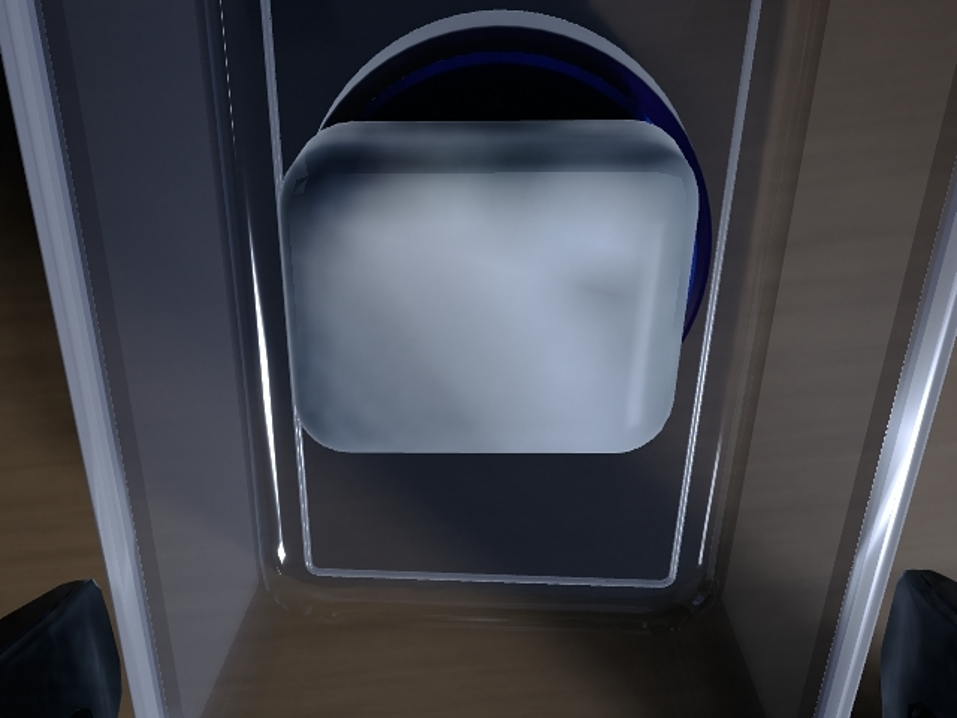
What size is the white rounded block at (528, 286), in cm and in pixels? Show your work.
Physical size ≈ 6.2 cm
Edges: (284, 286), (689, 286)
Apparent size = 689 − 284 = 405 px
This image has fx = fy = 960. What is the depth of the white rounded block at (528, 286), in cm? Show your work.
Depth = focal length × physical size ÷ apparent size = 960 × 6.2 ÷ 405 = 14.7 cm
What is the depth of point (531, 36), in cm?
15.9
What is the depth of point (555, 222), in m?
0.14
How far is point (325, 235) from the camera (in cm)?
14.2
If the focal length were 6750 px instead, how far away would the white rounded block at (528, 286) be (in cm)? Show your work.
Depth = focal length × physical size ÷ apparent size = 6750 × 6.2 ÷ 405 = 103.3 cm
